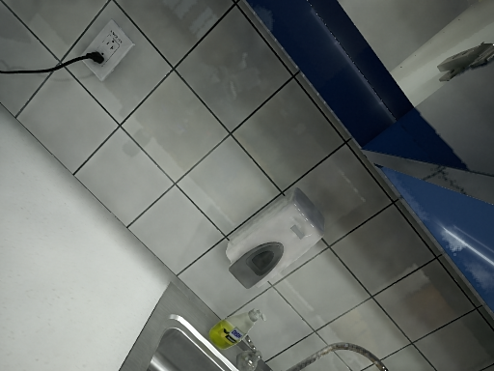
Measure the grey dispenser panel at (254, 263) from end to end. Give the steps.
Physical size ≈ 14.2 cm
Endpoints: (237, 279), (280, 242)
Size in the image = √((280 − 237)² + (279 − 242)²) = 57 px
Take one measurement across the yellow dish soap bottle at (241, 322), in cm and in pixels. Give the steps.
Physical size ≈ 15.6 cm
Endpoints: (213, 343), (258, 310)
Size in the image = √((258 − 213)² + (343 − 310)²) = 56 px
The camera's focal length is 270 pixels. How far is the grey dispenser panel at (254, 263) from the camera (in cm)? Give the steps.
Depth = focal length × physical size / size in the image = 270 × 14.2 / 57 = 67.3 cm
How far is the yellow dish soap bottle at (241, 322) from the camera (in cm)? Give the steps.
Depth = focal length × physical size / size in the image = 270 × 15.6 / 56 = 75.2 cm
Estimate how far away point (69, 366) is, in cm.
46.0
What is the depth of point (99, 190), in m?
0.756
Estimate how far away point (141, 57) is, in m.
0.654
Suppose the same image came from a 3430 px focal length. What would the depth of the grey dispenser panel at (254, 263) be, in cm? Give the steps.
Depth = focal length × physical size / size in the image = 3430 × 14.2 / 57 = 854.5 cm
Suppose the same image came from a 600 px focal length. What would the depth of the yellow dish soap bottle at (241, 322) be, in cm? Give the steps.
Depth = focal length × physical size / size in the image = 600 × 15.6 / 56 = 167.1 cm
